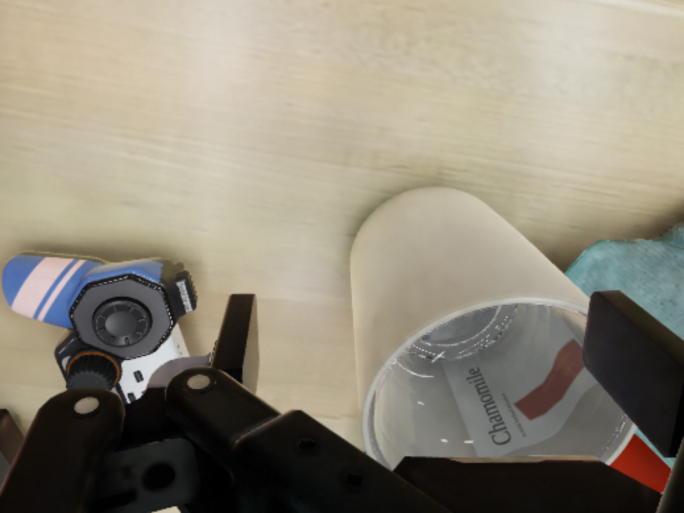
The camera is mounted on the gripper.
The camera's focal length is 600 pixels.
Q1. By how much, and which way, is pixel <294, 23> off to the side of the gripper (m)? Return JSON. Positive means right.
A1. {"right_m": -0.033}

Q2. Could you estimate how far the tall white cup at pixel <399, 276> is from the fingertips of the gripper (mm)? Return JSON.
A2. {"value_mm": 61}

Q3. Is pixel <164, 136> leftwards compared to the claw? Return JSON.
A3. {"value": true}

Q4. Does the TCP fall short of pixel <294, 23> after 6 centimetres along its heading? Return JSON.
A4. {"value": true}

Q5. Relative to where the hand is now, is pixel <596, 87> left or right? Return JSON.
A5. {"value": "right"}

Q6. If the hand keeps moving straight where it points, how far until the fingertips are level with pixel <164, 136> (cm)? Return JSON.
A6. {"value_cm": 13.2}

